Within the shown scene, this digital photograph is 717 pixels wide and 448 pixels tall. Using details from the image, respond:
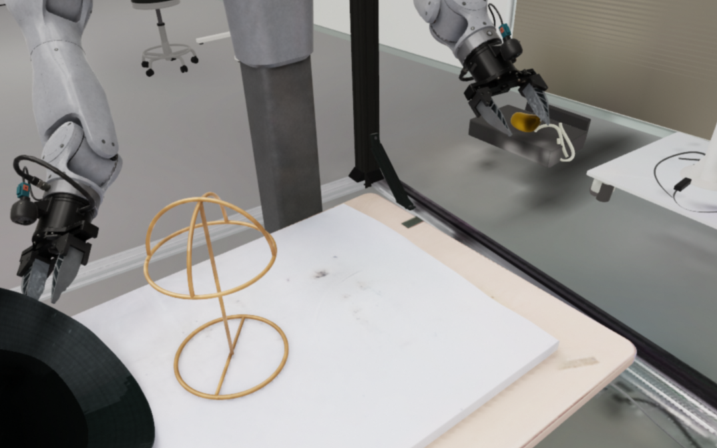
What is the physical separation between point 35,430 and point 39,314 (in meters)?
0.143

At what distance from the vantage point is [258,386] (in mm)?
724

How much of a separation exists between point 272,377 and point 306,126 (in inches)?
24.24

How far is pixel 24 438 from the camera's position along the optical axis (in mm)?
648

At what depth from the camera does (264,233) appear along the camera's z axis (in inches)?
25.95

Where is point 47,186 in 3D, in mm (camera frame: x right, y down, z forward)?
(-444, -53, 773)

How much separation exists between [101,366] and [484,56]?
0.767 metres

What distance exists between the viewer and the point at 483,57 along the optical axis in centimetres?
95.4

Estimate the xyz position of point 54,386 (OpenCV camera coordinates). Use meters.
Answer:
(-0.386, 0.207, 0.681)

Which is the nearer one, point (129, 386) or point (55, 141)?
point (129, 386)

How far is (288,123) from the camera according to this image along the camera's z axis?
45.58 inches

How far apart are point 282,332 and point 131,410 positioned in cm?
22.7

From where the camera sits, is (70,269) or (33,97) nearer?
(70,269)

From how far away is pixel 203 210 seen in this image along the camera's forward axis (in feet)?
2.121

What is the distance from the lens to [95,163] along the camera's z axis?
2.718ft

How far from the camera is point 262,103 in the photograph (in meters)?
1.117

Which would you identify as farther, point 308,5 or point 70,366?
point 308,5
